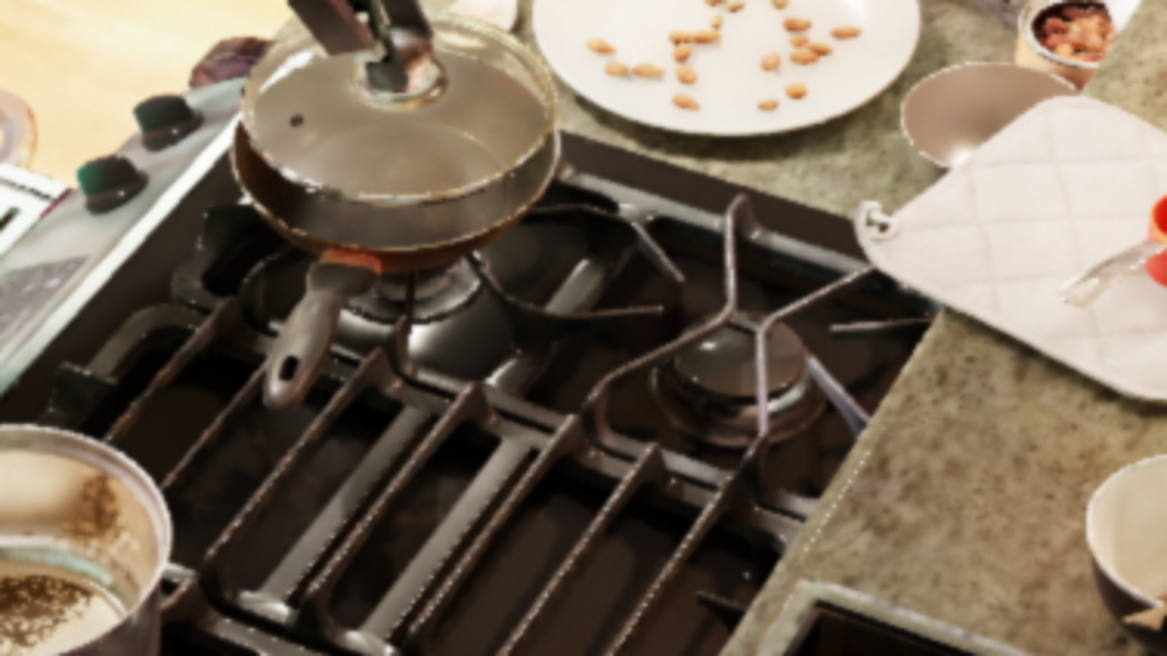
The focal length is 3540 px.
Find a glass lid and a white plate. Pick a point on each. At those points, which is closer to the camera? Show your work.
Glass lid: pixel (292, 94), depth ≈ 213.9 cm
White plate: pixel (639, 17), depth ≈ 240.9 cm
Depths: 213.9 < 240.9
Answer: glass lid
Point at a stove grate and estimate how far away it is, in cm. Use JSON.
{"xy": [450, 546], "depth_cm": 200.6}
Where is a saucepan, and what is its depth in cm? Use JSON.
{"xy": [20, 645], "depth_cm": 191.4}
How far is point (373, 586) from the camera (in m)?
2.020
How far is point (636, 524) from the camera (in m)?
2.049
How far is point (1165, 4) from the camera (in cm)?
212.6
